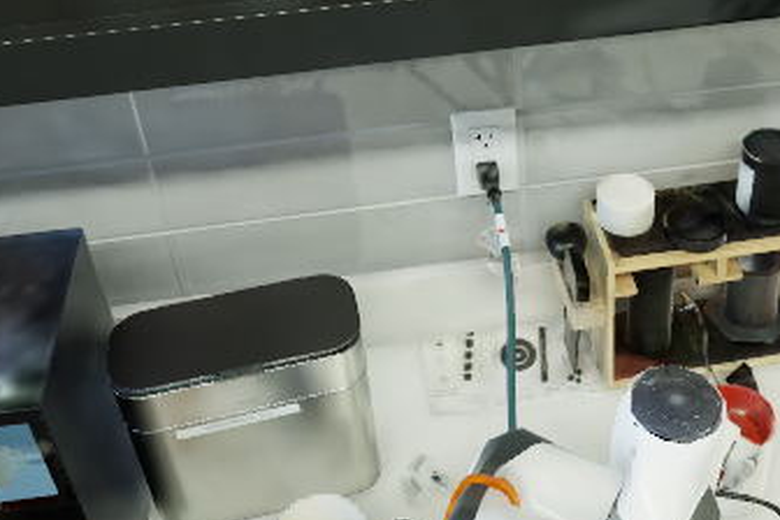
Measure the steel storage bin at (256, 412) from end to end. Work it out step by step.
Actual size ~ 23.6 cm
Endpoints: (127, 431), (368, 373)
Apparent size = sqrt((368 - 127)**2 + (431 - 373)**2) = 248 px
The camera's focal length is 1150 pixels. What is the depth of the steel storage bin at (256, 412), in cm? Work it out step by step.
Distance from the camera = focal length * actual size / apparent size = 1150 * 23.6 / 248 = 109.4 cm
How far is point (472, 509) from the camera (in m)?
0.70
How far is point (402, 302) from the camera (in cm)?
138.3
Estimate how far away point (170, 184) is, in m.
1.25
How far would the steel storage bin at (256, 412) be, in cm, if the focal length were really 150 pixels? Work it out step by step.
Distance from the camera = focal length * actual size / apparent size = 150 * 23.6 / 248 = 14.3 cm
